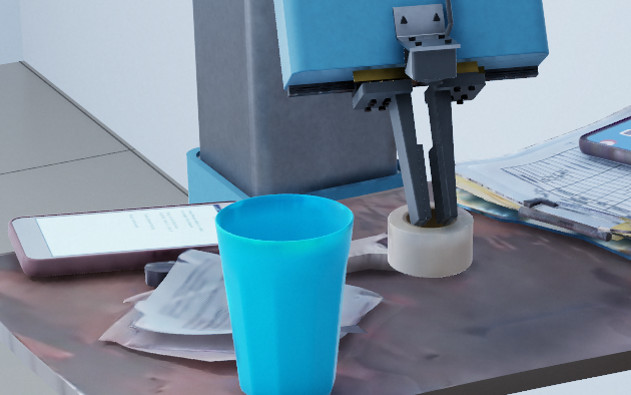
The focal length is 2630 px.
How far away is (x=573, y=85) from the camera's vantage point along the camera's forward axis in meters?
3.153

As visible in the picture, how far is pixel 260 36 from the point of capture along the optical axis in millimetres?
1964

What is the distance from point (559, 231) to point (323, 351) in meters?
0.287

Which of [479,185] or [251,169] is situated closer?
[479,185]

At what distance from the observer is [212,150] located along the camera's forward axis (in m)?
2.074

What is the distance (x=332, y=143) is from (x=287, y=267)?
2.194 feet

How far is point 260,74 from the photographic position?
1974 mm

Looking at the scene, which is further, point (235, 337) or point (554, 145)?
point (554, 145)

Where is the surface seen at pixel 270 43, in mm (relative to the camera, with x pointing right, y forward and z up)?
(-33, 1967, 115)

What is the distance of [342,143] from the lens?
2022 mm

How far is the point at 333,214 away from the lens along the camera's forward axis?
55.36 inches

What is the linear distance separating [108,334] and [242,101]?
1.777 feet

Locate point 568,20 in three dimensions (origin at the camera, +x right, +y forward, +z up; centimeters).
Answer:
(30.0, 313.5, 21.0)

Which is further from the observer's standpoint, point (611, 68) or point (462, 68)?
point (611, 68)

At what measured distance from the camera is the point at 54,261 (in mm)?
1559

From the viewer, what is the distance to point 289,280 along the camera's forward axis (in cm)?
135.9

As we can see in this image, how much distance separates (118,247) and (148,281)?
0.039m
